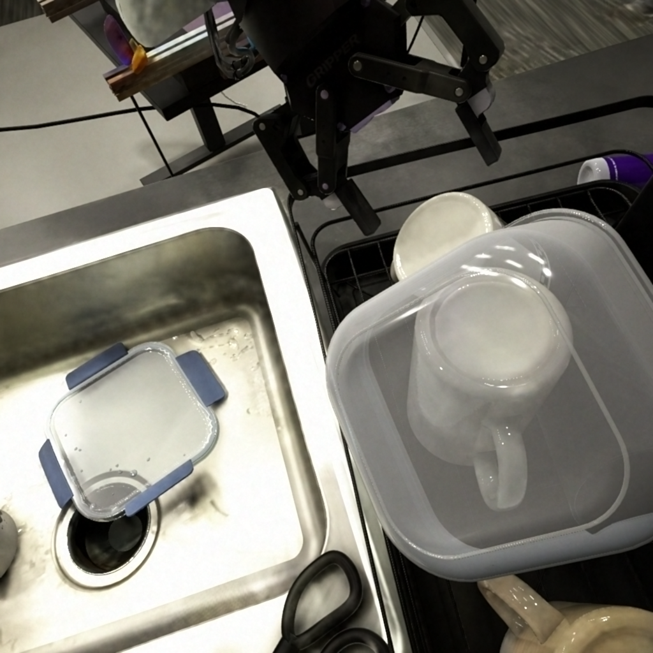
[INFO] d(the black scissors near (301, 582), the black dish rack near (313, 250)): 244 millimeters
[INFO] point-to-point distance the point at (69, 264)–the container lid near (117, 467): 223 millimeters
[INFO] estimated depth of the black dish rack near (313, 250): 400 millimeters
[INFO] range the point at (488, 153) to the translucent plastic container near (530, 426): 159 millimeters
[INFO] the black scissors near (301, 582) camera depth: 349 millimeters
